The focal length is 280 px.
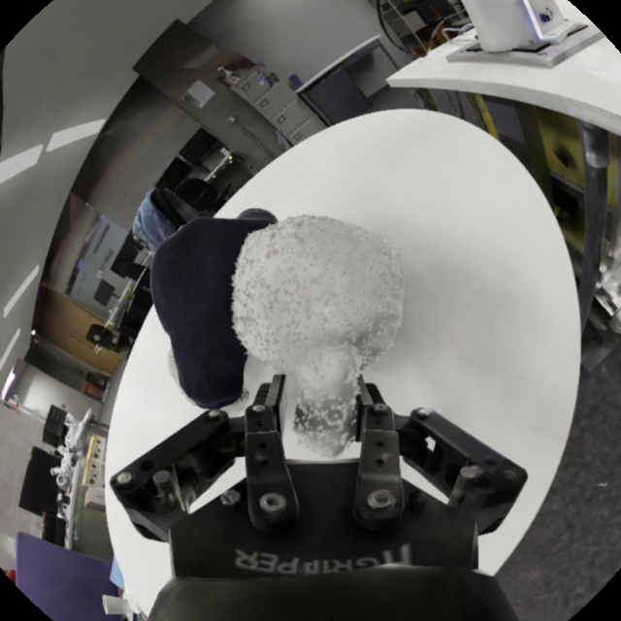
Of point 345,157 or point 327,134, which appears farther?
point 327,134

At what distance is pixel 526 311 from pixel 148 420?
0.617m

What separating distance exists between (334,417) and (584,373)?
0.886 metres

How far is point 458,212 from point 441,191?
0.144 ft

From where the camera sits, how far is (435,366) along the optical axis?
0.573 feet

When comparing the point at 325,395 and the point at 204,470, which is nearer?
the point at 204,470

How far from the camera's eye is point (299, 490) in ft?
0.226

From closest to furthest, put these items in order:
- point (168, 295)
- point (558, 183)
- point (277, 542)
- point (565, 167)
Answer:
point (277, 542) → point (168, 295) → point (565, 167) → point (558, 183)

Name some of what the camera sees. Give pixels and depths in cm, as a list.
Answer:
- white stuffed toy (282, 274): 13.2 cm

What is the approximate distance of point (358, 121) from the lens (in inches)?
20.60

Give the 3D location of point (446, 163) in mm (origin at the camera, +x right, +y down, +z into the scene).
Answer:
(158, -170, 264)

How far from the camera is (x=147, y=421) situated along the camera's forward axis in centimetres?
47.4

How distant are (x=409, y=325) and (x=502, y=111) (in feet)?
1.458

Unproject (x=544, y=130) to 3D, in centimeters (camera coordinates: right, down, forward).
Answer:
(48.9, -37.6, 34.3)

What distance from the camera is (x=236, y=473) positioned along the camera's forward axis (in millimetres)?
244

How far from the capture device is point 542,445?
3.98 inches

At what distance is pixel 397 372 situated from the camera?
0.193m

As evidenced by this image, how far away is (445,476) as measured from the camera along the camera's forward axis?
0.279 feet
